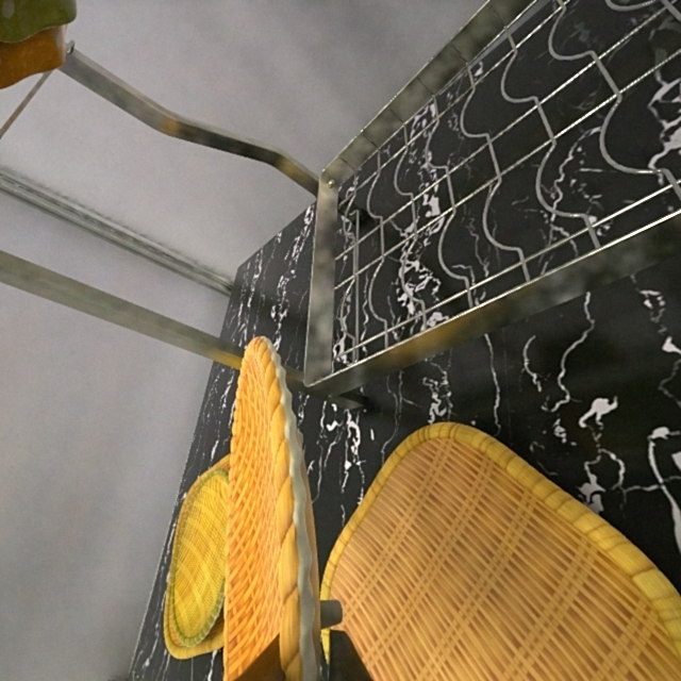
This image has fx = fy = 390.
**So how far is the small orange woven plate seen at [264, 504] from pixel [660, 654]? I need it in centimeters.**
17.8 cm or so.

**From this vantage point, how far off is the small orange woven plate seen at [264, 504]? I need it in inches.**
7.6 in, roughly.

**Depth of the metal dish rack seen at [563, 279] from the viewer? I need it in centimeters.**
Its depth is about 19.6 cm.

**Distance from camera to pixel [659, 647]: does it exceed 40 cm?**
nope

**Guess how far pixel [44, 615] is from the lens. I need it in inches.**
23.1 in from the camera.

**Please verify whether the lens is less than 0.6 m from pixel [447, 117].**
yep

